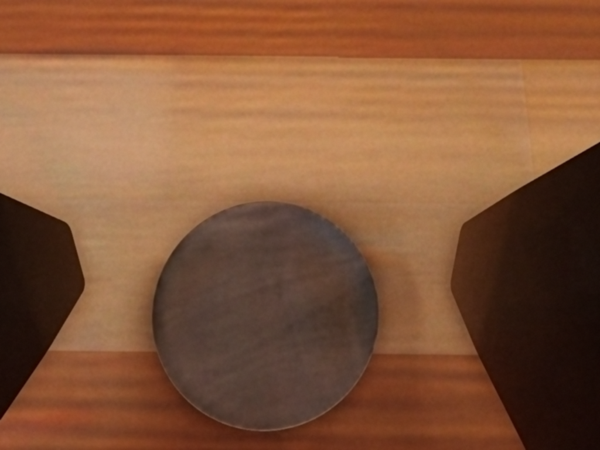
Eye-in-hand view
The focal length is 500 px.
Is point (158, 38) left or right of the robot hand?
left
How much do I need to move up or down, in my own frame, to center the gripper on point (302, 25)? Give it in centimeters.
2.4 centimeters up
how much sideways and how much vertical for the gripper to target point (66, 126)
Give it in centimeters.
4.2 centimeters left / 0.8 centimeters up
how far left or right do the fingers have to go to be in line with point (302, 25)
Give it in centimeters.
0.5 centimeters right
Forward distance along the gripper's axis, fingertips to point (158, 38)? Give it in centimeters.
4.8 centimeters
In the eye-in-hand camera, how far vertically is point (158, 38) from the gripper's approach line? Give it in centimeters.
2.2 centimeters up
